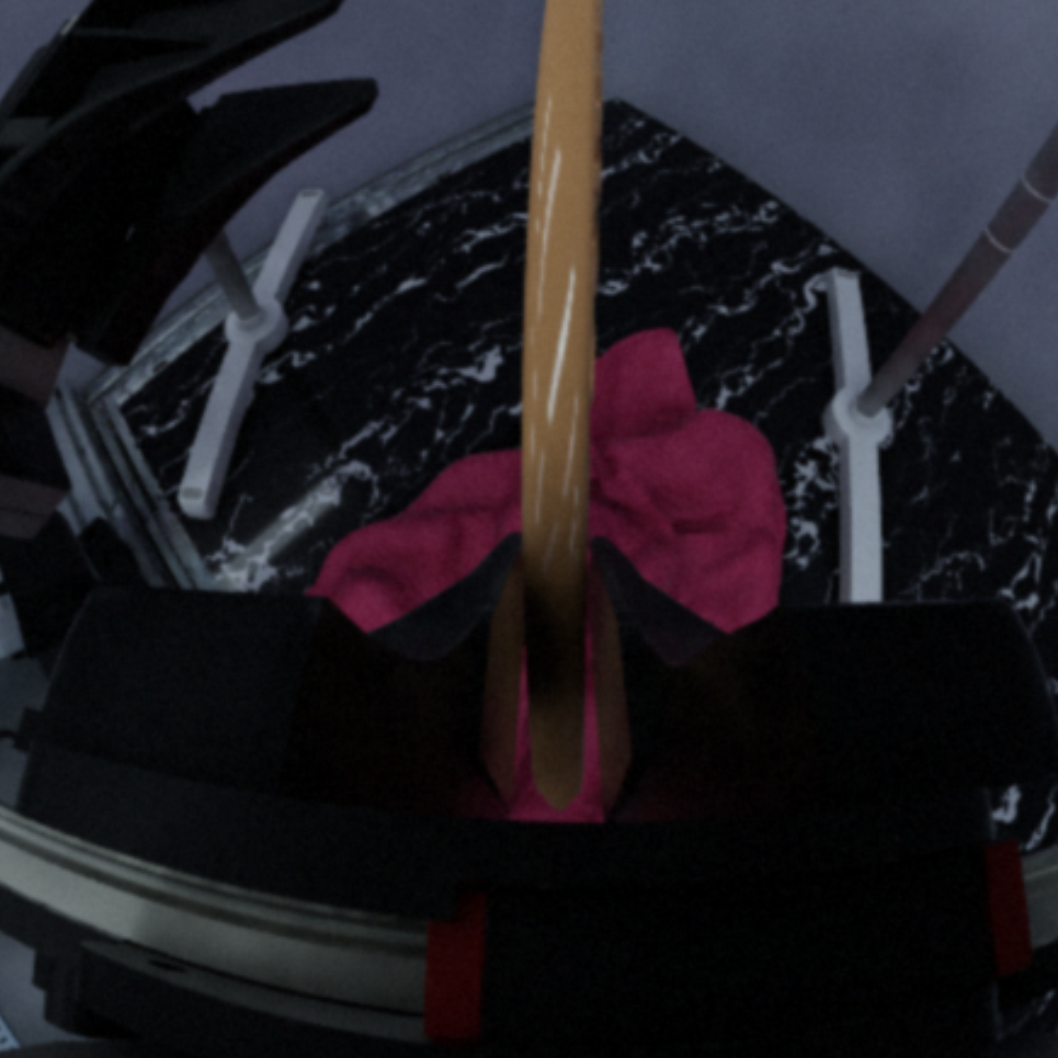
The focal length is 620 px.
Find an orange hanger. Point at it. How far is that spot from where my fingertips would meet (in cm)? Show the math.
Where the fingertips would meet: pixel (558, 533), depth ≈ 14.2 cm
Orange hanger: pixel (571, 353), depth ≈ 11.3 cm
Ahead = object depth - fingertip depth = 11.3 - 14.2 = -2.9 cm
Right of the fingertips ≈ 0.3 cm
Down from the fingertips ≈ -3.4 cm
Distance = √(ahead² + right² + down²) = √((-2.9)² + 0.3² + (-3.4)²) = 4.5 cm
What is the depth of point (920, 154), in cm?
45.6
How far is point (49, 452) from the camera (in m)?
0.141
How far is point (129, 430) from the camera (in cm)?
47.8
